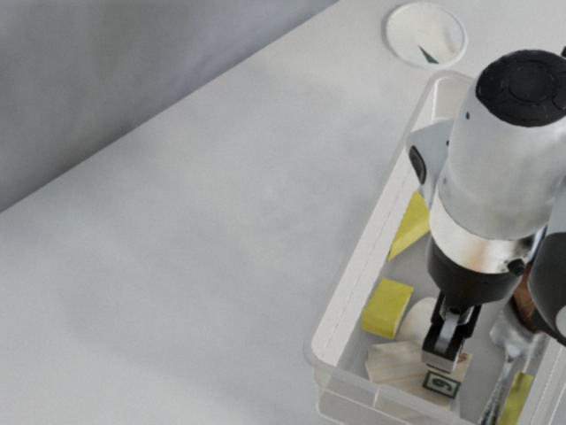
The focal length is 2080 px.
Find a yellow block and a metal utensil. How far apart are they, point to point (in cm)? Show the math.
Yellow block: at (389, 306), depth ≈ 176.9 cm
Metal utensil: at (521, 341), depth ≈ 178.4 cm
Difference across the image ≈ 11.8 cm
Depth difference = 178.4 − 176.9 = 1.5 cm
Total distance = √(difference across the image² + depth difference²) = √(11.8² + 1.5²) = 11.9 cm
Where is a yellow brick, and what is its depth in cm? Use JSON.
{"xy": [518, 384], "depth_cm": 172.9}
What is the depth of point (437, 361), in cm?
161.5
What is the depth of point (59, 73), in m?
1.709
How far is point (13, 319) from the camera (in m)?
1.750
